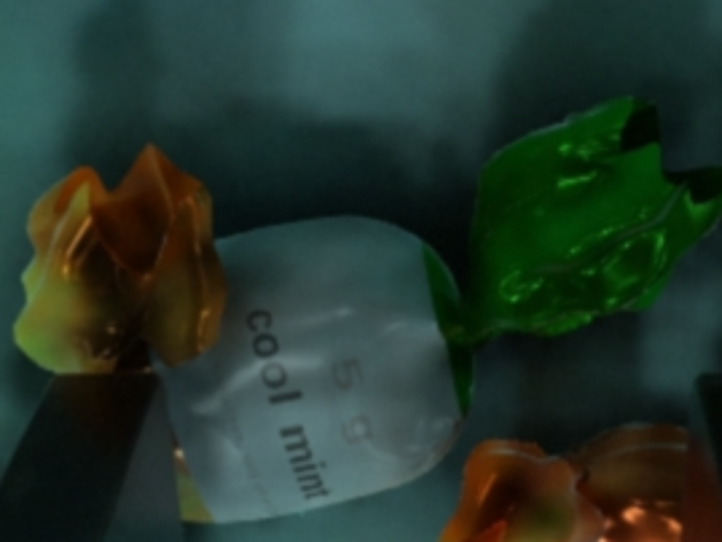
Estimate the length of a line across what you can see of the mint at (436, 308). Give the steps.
True span ≈ 4.5 cm
Edges: (21, 351), (665, 285)
Span in pixels = sqrt((665 - 21)^2 + (351 - 285)^2) = 647 px
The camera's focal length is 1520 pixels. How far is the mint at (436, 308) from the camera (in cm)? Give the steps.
Distance = focal length * true span / span in pixels = 1520 * 4.5 / 647 = 10.6 cm
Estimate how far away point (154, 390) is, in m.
0.096
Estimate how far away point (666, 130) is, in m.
0.111
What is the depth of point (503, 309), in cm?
10.7
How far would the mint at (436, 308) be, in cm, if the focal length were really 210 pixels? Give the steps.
Distance = focal length * true span / span in pixels = 210 * 4.5 / 647 = 1.5 cm
